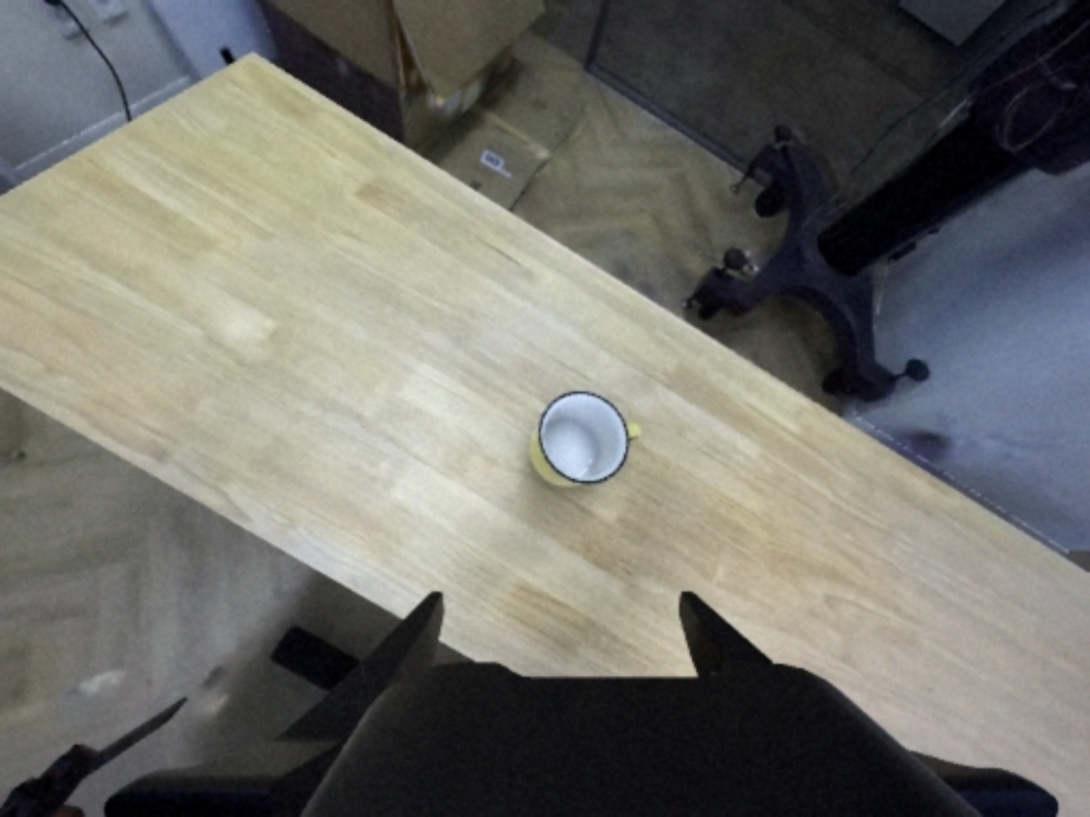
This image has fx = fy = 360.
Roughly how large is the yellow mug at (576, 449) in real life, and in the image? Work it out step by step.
Real span ≈ 10.6 cm
Opposite edges: (556, 484), (605, 400)
Span in pixels = √((605 − 556)² + (484 − 400)²) = 97 px
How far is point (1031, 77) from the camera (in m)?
0.78
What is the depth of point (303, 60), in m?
1.29
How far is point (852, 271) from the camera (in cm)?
128.9
